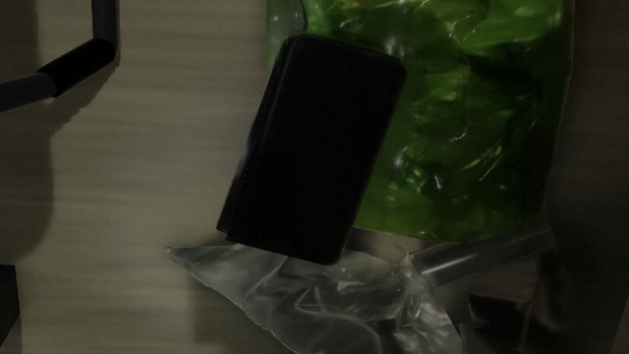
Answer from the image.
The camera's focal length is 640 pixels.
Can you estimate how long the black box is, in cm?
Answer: 15.3
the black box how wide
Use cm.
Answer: 8.7
